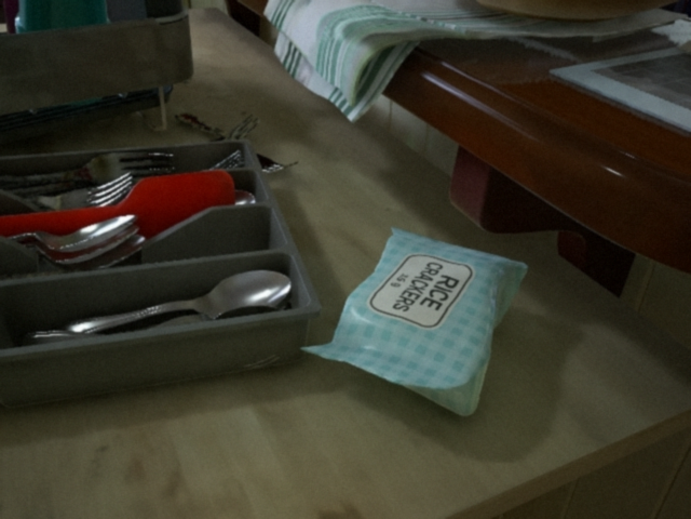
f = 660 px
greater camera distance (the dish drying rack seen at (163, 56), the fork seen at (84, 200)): the dish drying rack
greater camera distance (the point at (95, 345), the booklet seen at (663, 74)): the booklet seen at (663, 74)
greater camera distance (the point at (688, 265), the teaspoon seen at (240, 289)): the teaspoon seen at (240, 289)
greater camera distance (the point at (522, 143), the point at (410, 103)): the point at (410, 103)
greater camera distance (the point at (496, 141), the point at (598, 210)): the point at (496, 141)
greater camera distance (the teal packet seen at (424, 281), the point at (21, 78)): the point at (21, 78)
